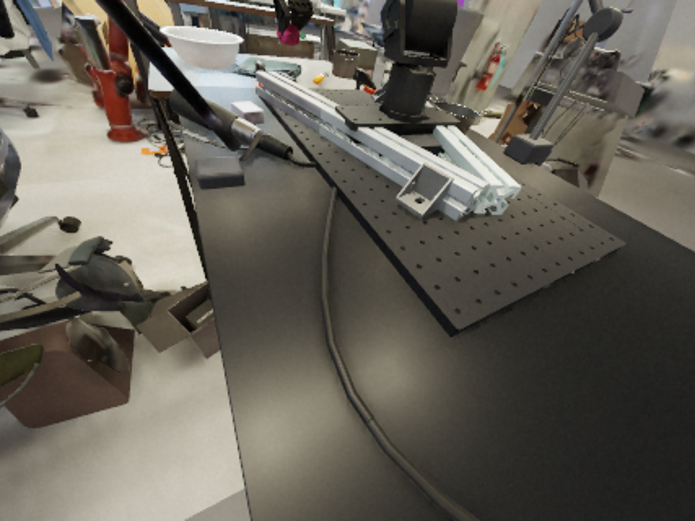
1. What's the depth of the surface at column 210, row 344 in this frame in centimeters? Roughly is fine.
78 centimeters
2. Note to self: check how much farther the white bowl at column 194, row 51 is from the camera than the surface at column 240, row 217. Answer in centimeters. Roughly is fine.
38 centimeters
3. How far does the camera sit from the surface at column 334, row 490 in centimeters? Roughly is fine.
13 centimeters
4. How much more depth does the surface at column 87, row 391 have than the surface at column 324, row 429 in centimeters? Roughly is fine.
46 centimeters
